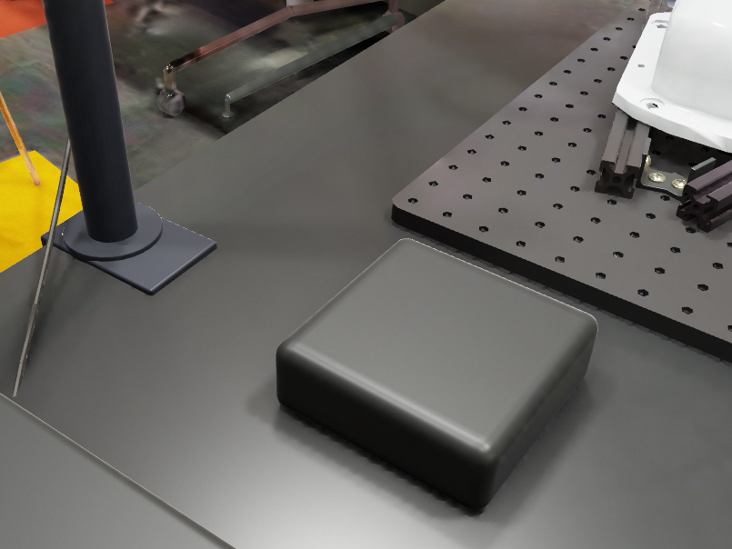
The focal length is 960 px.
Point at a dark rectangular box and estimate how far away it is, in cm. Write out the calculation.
Location: (448, 342)
Opposite edges: (329, 300), (549, 422)
Size in the image = √((549 - 329)² + (422 - 300)²) = 252 px
Actual size ≈ 12.2 cm
Depth = focal length × actual size / size in the image = 960 × 12.2 / 252 = 46.5 cm
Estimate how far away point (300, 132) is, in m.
0.703
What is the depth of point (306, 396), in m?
0.464
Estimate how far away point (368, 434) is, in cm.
44.9
